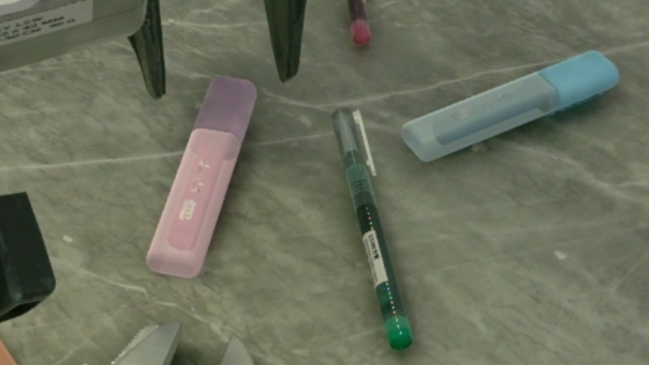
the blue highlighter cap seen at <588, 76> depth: 57.3 centimeters
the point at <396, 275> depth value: 49.2 centimeters
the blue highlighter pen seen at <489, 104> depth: 55.6 centimeters
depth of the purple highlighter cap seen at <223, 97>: 54.1 centimeters
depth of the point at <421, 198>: 52.8 centimeters
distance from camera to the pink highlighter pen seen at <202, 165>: 50.9 centimeters
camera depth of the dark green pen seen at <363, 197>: 51.0 centimeters
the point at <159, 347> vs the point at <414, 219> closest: the point at <159, 347>
